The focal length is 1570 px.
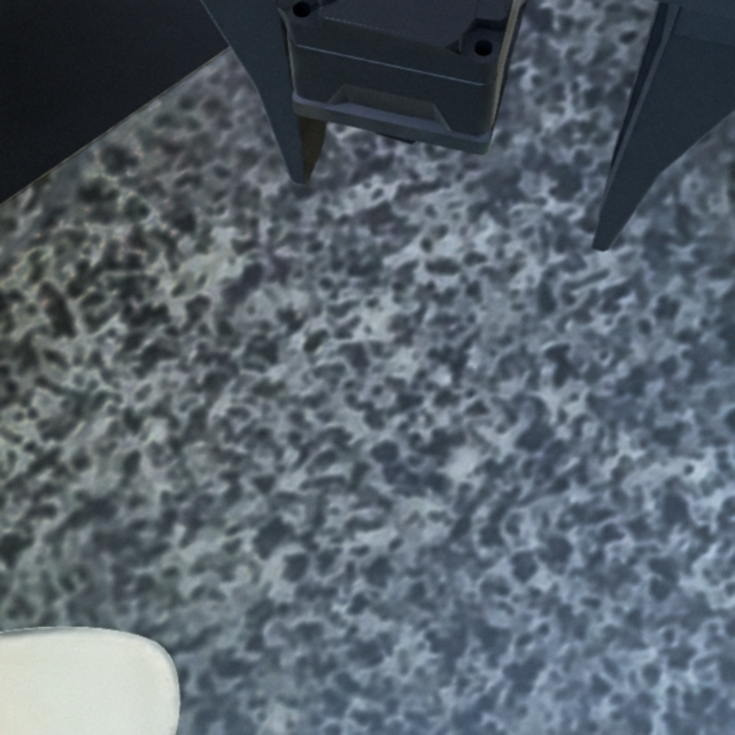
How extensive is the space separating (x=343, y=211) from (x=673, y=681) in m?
0.157

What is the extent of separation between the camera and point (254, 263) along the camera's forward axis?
0.442 metres

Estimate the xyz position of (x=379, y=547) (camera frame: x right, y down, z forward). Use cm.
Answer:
(0.3, 4.9, 42.8)

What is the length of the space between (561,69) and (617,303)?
0.229ft

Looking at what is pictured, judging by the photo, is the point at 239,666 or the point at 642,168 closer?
the point at 642,168

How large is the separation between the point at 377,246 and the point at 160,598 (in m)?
0.115

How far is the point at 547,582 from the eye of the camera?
424mm

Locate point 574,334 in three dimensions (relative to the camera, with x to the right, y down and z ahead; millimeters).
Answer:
(57, -9, 435)

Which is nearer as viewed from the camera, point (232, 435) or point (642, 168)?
point (642, 168)

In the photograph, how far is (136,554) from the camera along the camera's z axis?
0.431 metres

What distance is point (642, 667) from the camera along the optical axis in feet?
1.375

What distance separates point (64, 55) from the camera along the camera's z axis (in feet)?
3.527

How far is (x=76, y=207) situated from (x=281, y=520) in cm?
10.7

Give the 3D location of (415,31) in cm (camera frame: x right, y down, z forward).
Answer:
(0.5, -3.7, 17.3)

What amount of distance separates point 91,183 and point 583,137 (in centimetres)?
14.1

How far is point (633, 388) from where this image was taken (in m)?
0.431

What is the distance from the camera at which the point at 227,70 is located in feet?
1.483

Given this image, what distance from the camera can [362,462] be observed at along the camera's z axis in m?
0.432

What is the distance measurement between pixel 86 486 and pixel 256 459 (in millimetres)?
48

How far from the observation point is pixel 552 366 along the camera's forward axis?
1.422 ft
